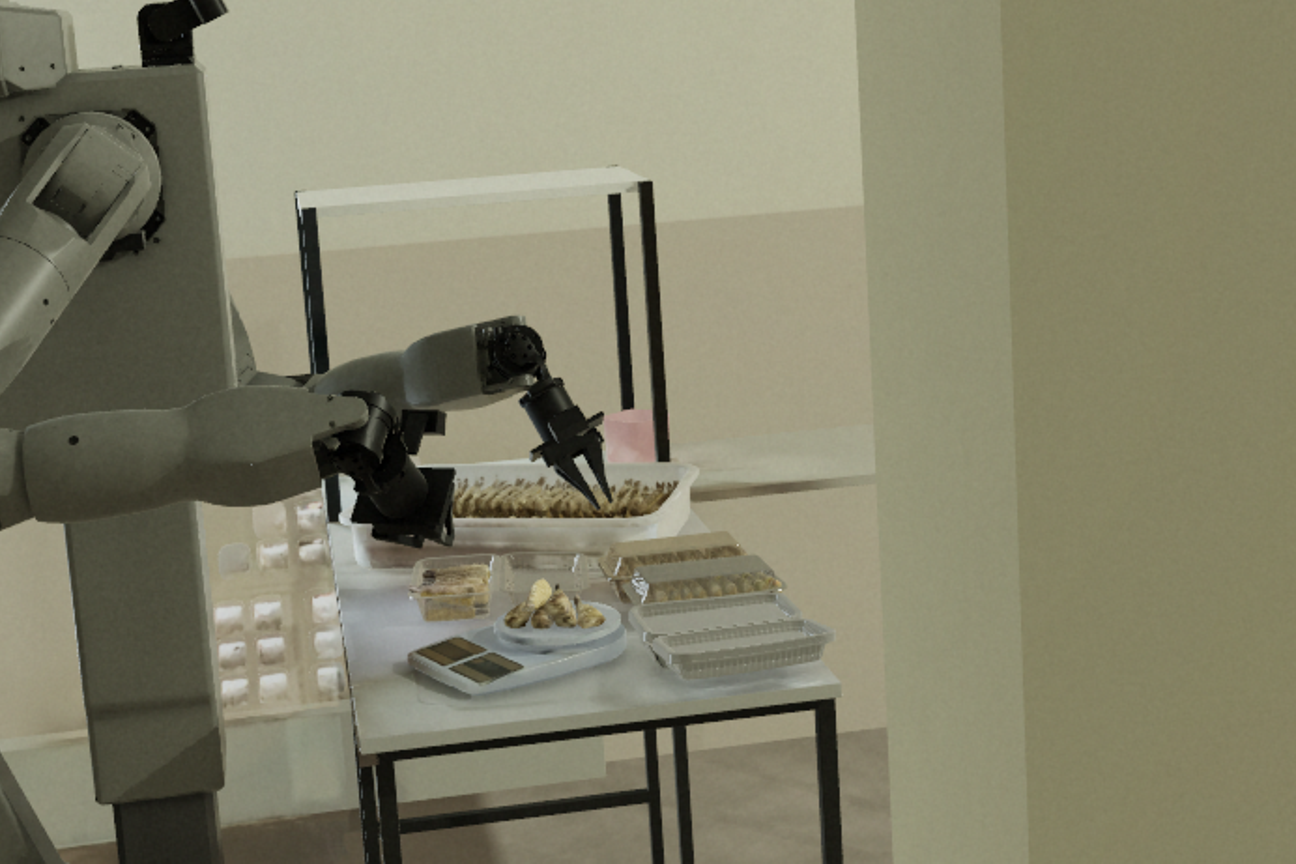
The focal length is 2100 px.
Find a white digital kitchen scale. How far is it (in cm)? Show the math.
Pixel: (455, 666)
Endpoints: (423, 672), (620, 623)
Size in the image = √((620 − 423)² + (672 − 623)²) = 203 px
True size ≈ 23.4 cm
Depth = focal length × true size ÷ size in the image = 2100 × 23.4 ÷ 203 = 242.1 cm
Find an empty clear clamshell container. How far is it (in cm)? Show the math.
Pixel: (760, 618)
Endpoints: (641, 644), (826, 625)
Size in the image = √((826 − 641)² + (644 − 625)²) = 186 px
True size ≈ 21.9 cm
Depth = focal length × true size ÷ size in the image = 2100 × 21.9 ÷ 186 = 247.3 cm
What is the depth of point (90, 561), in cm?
250.3
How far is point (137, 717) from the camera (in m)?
2.551
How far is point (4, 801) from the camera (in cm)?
257.9
